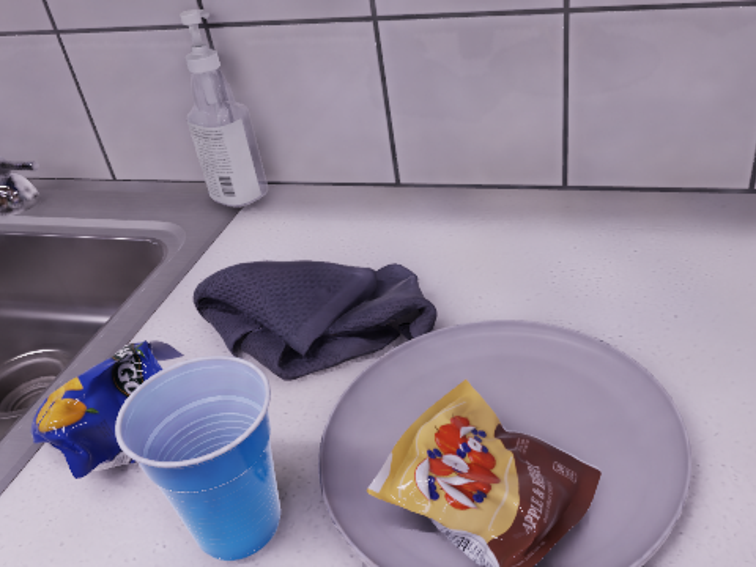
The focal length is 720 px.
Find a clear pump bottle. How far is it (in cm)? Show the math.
Location: (224, 126)
Edges: (207, 72), (240, 206)
Size in the image = √((240 - 207)² + (206 - 72)²) = 138 px
Physical size ≈ 15.9 cm
Distance from the camera = focal length · physical size / size in the image = 720 · 15.9 / 138 = 83.0 cm
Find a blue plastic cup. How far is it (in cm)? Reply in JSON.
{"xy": [205, 463], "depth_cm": 40.8}
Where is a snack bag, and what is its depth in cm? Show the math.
Location: (470, 460)
Edges: (407, 430), (564, 535)
Size in the image = √((564 - 407)² + (535 - 430)²) = 189 px
Physical size ≈ 12.2 cm
Distance from the camera = focal length · physical size / size in the image = 720 · 12.2 / 189 = 46.5 cm
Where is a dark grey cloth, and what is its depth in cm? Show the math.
Location: (315, 309)
Edges: (220, 336), (413, 272)
Size in the image = √((413 - 220)² + (336 - 272)²) = 203 px
Physical size ≈ 19.3 cm
Distance from the camera = focal length · physical size / size in the image = 720 · 19.3 / 203 = 68.5 cm
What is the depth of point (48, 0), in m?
0.850
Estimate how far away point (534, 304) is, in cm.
67.5
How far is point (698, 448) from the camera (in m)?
0.521
